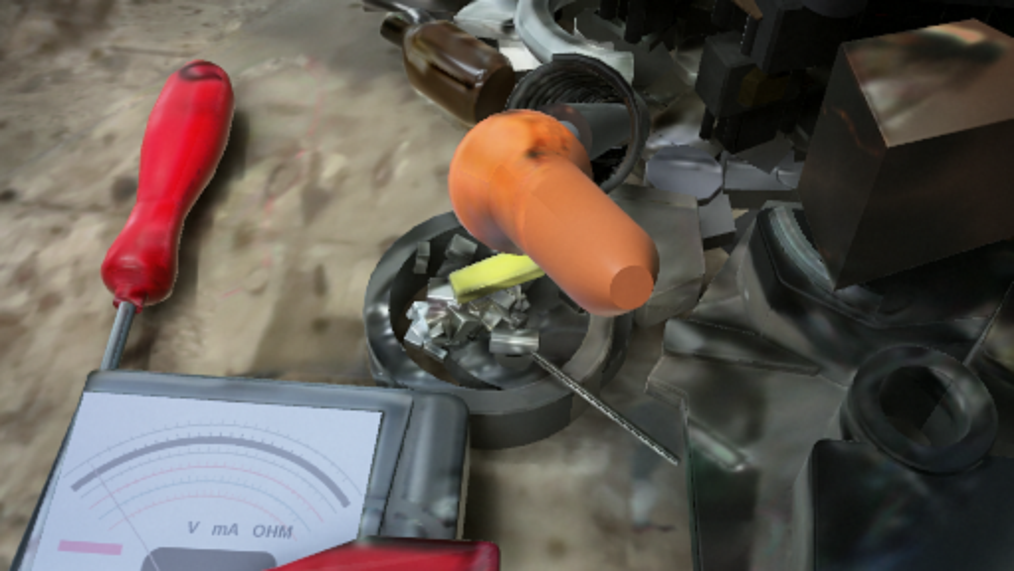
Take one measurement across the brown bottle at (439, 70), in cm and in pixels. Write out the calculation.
Physical size ~ 3.0 cm
Endpoints: (424, 94), (466, 31)
Size in the image = sqrt((466 - 424)**2 + (94 - 31)**2) = 76 px
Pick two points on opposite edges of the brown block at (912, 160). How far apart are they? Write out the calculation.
Physical size ~ 6.9 cm
Endpoints: (890, 33), (931, 261)
Size in the image = sqrt((931 - 890)**2 + (261 - 33)**2) = 232 px
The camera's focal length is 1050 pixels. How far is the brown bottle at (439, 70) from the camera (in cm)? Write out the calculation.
Distance = focal length * physical size / size in the image = 1050 * 3.0 / 76 = 41.4 cm
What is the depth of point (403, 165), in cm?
40.5
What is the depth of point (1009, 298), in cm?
31.2
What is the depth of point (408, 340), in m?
0.333
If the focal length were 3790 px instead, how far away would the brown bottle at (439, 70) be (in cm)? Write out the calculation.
Distance = focal length * physical size / size in the image = 3790 * 3.0 / 76 = 149.6 cm
